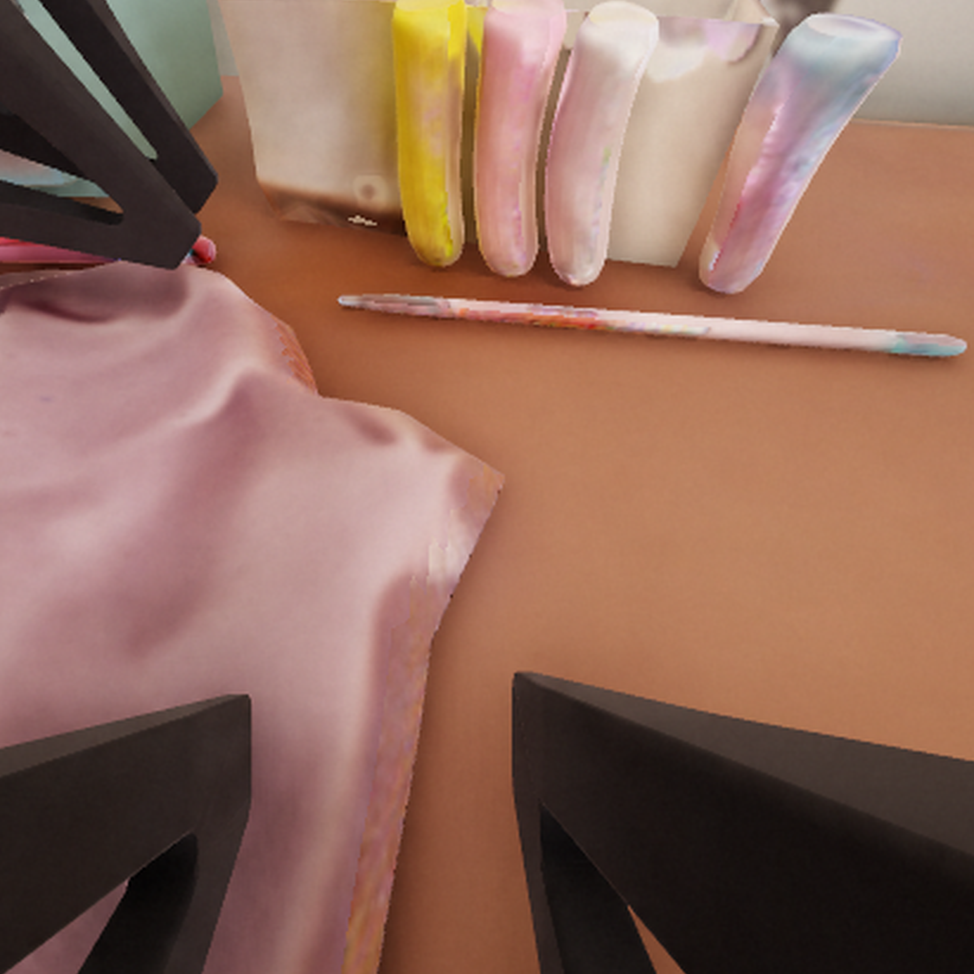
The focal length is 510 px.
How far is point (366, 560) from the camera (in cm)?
9.4
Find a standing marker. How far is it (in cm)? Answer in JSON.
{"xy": [816, 112], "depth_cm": 11.9}
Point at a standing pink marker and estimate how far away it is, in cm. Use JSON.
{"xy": [503, 195], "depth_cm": 14.9}
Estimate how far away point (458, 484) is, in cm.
10.6
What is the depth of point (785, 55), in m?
0.120
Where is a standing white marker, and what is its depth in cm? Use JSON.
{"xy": [593, 100], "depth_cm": 12.4}
